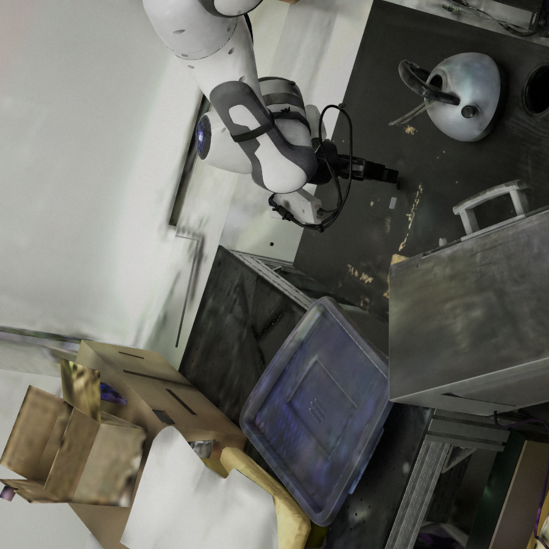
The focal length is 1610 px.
[INFO] relative depth the spot at (386, 70) wrt the grey mini oven at (508, 316): 0.7 meters
[INFO] the blue grey bin lid at (294, 415) distance from lens: 2.6 meters
[INFO] estimated 3D distance, the open carton at (61, 430) to the grey mini oven at (508, 316): 1.1 meters
[INFO] the open carton at (61, 430) depth: 2.9 meters
[INFO] the grey kettle at (459, 116) depth estimate: 2.4 meters
[INFO] measured distance the white sheet at (166, 517) to the orange handled clamp at (539, 15): 1.0 meters
[INFO] est. distance the blue grey bin lid at (294, 415) to the spot at (386, 70): 0.6 meters
